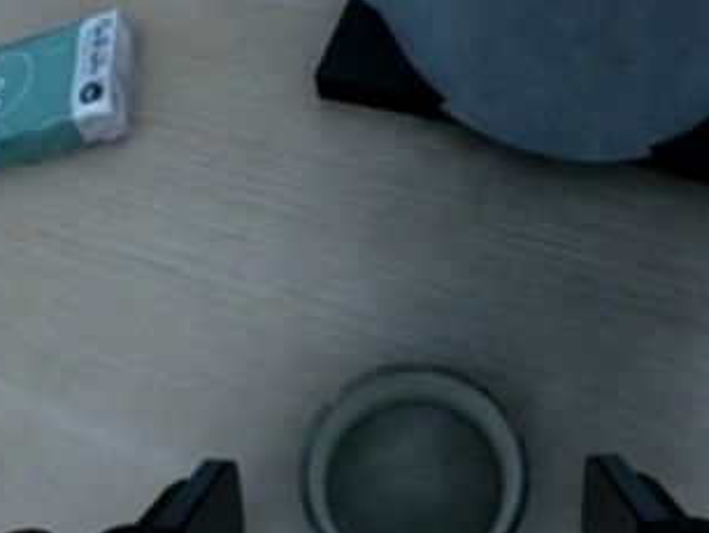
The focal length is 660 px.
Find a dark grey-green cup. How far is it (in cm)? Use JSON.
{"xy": [421, 480], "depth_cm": 18.2}
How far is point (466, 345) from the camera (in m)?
0.20
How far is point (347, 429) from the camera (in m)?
0.19
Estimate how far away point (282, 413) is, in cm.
19.4
